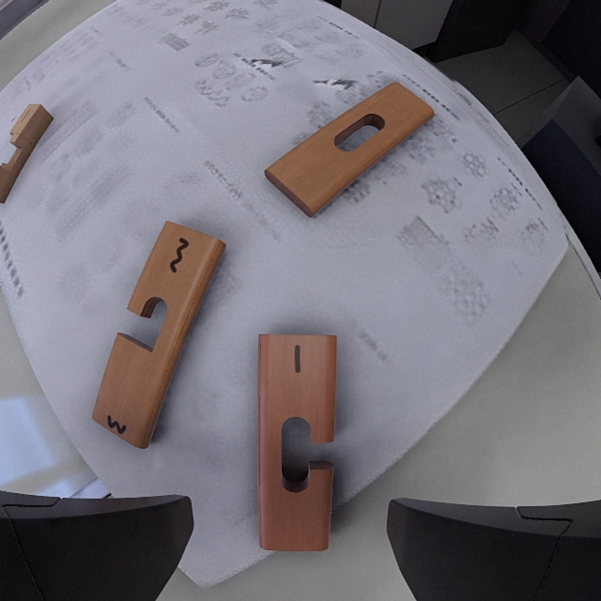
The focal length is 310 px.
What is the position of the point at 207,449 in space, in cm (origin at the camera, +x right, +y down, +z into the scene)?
(-3.7, 5.9, 11.0)

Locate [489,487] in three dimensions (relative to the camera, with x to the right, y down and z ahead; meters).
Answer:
(0.090, 0.090, 0.109)

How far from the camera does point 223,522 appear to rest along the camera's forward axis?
0.343 ft

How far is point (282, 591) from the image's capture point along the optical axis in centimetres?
10.1

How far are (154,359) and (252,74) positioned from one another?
0.501 feet

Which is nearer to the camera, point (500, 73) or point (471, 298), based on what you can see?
point (471, 298)

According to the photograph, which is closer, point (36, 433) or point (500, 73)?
point (36, 433)

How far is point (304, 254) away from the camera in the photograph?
0.400ft

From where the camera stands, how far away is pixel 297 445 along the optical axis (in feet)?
0.36

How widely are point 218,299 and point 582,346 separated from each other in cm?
19.1

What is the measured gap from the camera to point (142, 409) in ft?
0.34

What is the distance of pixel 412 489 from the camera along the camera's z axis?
0.360ft

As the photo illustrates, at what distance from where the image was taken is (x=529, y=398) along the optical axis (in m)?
0.12

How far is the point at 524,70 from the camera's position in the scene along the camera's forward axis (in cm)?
99.1

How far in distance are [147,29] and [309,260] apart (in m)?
0.22

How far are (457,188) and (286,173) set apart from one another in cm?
8.1
